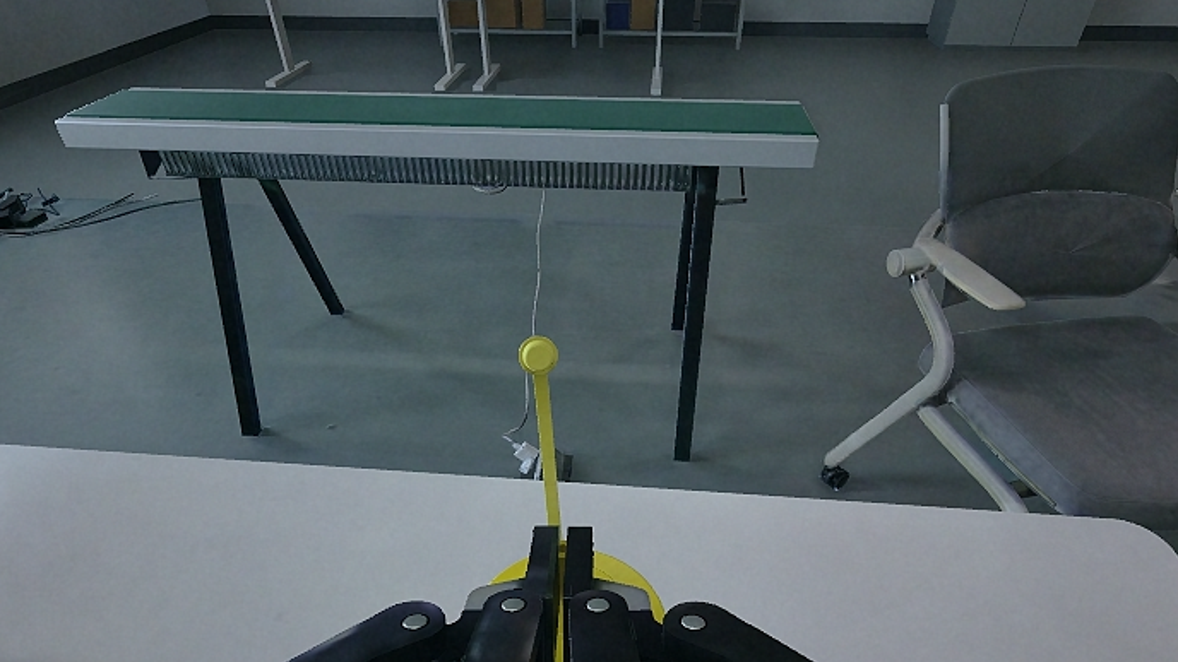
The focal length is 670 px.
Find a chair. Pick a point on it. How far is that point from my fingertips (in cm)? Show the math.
Where the fingertips would meet: pixel (564, 558), depth ≈ 18.2 cm
Chair: pixel (1076, 440), depth ≈ 94.8 cm
Forward = object depth - fingertip depth = 94.8 - 18.2 = 76.6 cm
Right of the fingertips ≈ 69.8 cm
Down from the fingertips ≈ 1.0 cm
Total distance = sqrt(forward^2 + right^2 + down^2) = sqrt(76.6^2 + 69.8^2 + 1.0^2) = 103.6 cm
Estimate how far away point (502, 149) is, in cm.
131.4
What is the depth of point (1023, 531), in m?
0.45
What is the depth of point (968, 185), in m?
1.03
